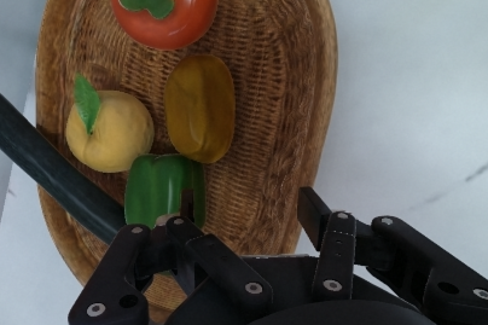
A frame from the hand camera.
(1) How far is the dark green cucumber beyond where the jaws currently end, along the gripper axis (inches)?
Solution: 4.3
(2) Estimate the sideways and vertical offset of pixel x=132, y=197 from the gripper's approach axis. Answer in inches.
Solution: 3.4 to the left, then 1.5 down
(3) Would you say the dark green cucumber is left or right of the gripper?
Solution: left
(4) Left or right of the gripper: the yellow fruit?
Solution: left
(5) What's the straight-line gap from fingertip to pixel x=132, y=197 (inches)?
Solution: 5.0
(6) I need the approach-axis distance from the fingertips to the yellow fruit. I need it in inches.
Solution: 4.1
